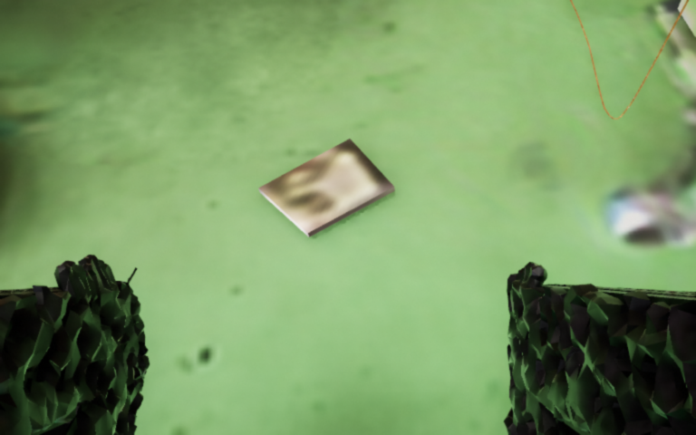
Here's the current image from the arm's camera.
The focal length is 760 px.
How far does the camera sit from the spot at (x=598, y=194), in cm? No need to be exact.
16
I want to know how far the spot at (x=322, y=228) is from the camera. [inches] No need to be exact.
6
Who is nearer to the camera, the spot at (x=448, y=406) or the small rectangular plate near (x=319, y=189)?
spot at (x=448, y=406)
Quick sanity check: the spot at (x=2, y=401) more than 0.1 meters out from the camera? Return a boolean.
False
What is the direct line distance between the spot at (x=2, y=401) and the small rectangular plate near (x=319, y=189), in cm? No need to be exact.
10
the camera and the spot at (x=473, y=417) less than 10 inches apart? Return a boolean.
True
